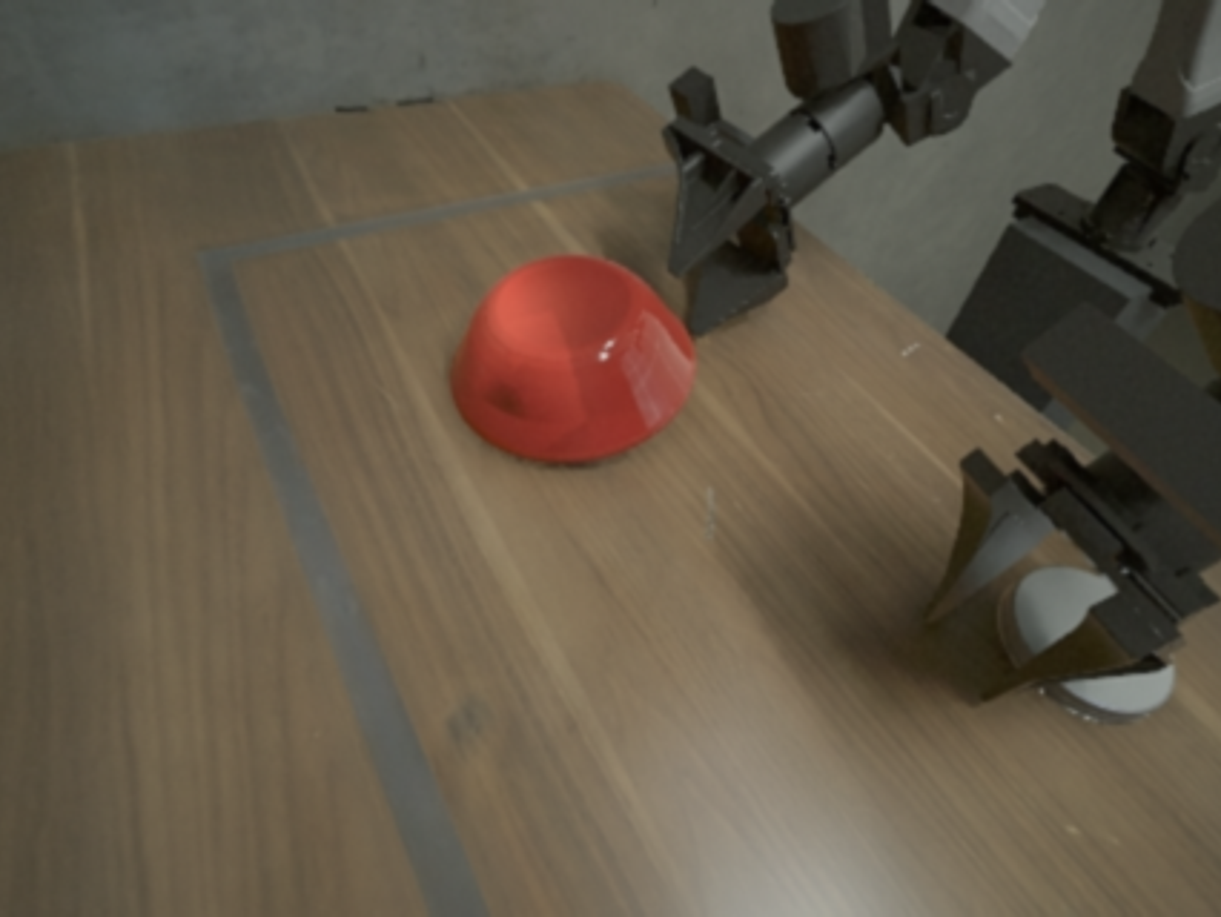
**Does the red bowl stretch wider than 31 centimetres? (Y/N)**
N

